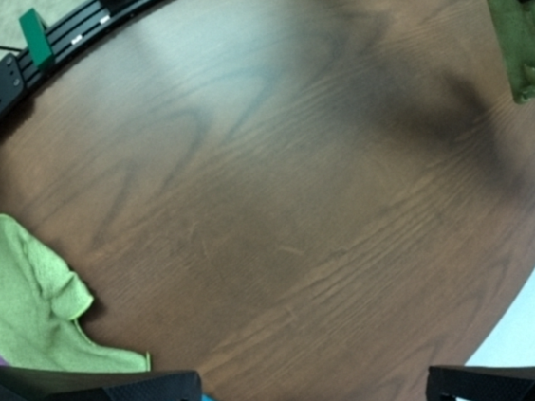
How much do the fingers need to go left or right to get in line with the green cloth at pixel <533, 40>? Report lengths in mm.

Maybe 280 millimetres right.

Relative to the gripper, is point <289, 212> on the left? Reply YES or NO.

YES.

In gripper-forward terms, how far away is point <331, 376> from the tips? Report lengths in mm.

286 millimetres in the pointing direction.

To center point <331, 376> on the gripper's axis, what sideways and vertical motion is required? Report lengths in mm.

Go 26 millimetres right and 138 millimetres down.

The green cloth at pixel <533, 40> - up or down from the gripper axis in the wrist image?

I'd say up.

